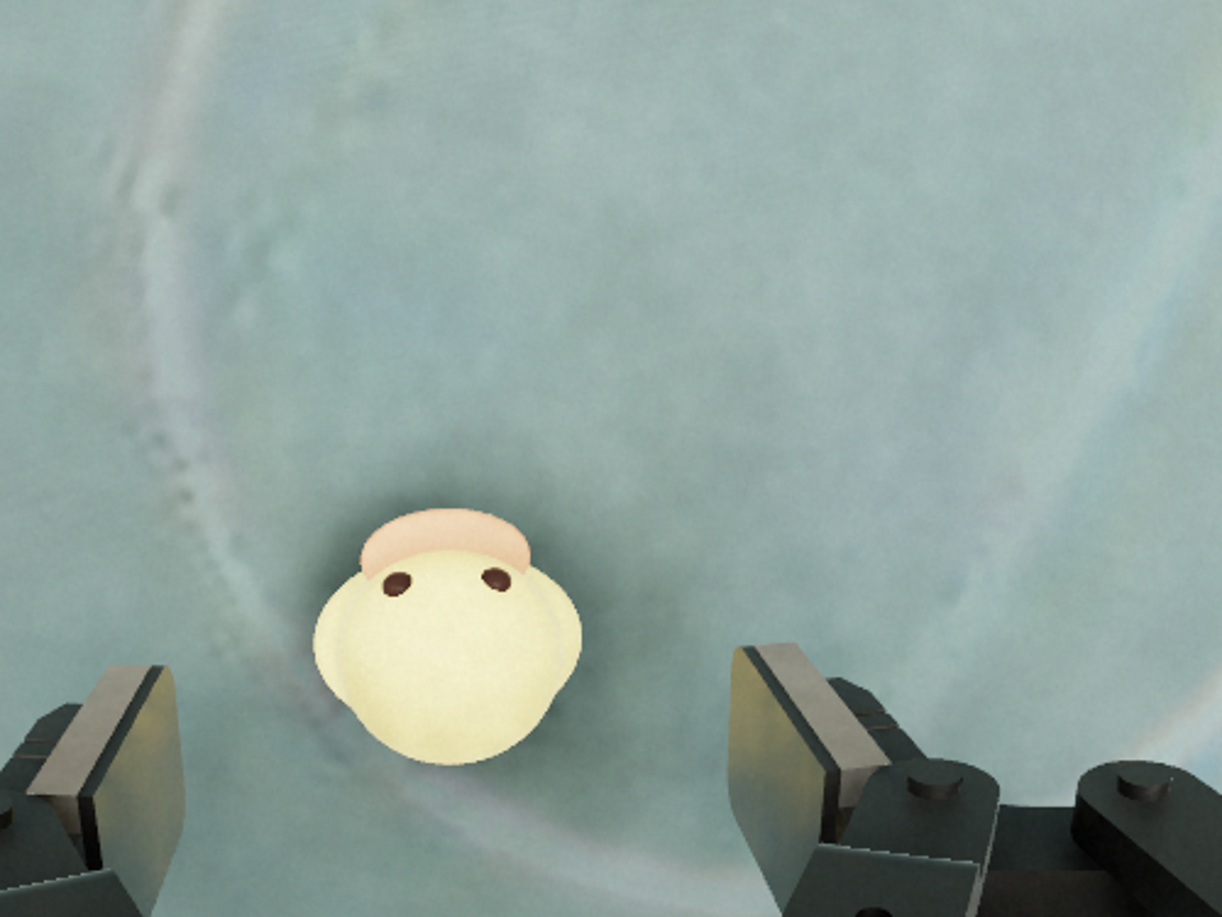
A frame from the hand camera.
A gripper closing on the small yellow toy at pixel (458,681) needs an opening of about 33 millimeters.
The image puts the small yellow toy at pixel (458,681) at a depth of 155 millimeters.
